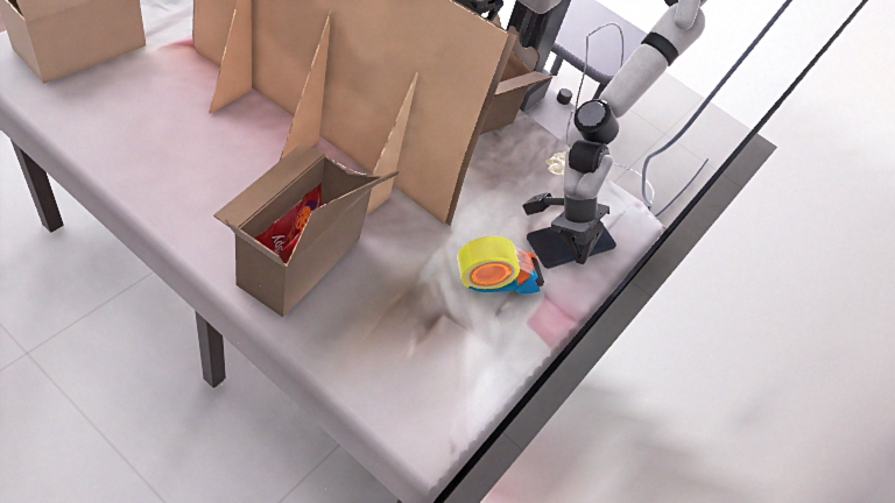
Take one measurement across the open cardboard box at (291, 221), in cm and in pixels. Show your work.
True size ≈ 24.7 cm
Endpoints: (235, 279), (344, 167)
Size in the image = √((344 − 235)² + (279 − 167)²) = 156 px
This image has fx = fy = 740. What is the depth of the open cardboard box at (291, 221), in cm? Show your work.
Depth = focal length × true size ÷ size in the image = 740 × 24.7 ÷ 156 = 117.2 cm
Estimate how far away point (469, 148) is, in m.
1.19
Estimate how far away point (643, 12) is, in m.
2.80
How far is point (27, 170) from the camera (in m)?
1.55
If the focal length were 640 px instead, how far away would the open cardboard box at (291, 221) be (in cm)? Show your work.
Depth = focal length × true size ÷ size in the image = 640 × 24.7 ÷ 156 = 101.3 cm
